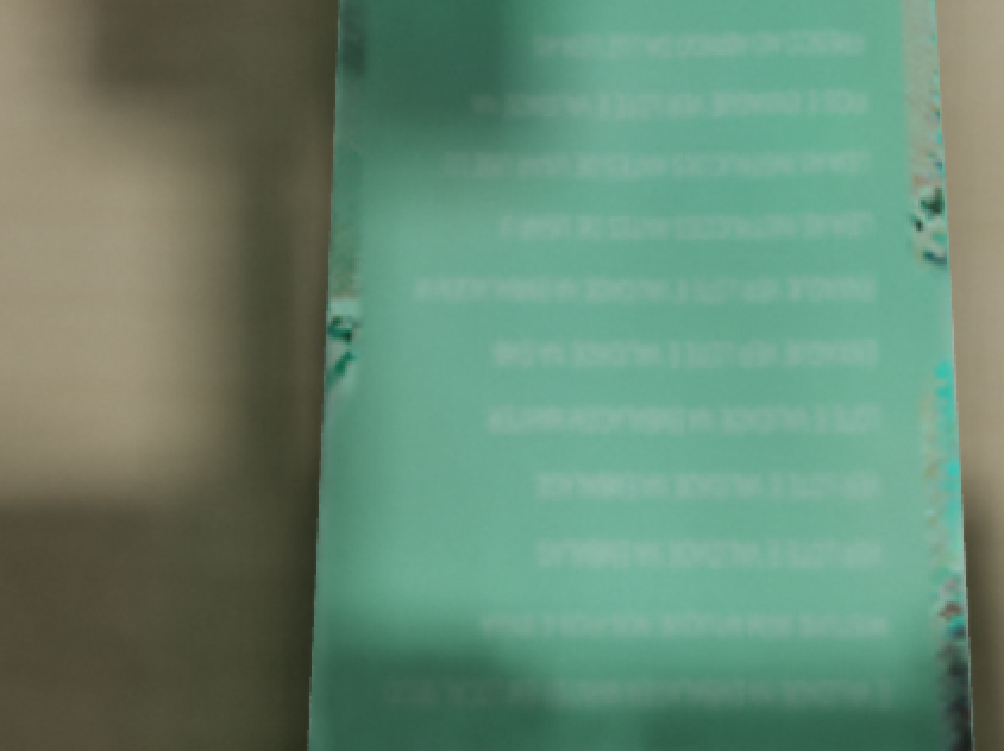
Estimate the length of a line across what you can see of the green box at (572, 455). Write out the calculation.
Actual size ~ 4.7 cm
Edges: (321, 455), (958, 455)
Size in the image = 958 - 321 = 637 px
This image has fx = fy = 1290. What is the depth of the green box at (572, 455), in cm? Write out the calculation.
Distance from the camera = focal length * actual size / size in the image = 1290 * 4.7 / 637 = 9.5 cm
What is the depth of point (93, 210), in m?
0.131
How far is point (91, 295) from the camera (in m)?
0.129
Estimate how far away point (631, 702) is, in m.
0.092
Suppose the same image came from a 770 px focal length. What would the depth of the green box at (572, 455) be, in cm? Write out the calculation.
Distance from the camera = focal length * actual size / size in the image = 770 * 4.7 / 637 = 5.7 cm
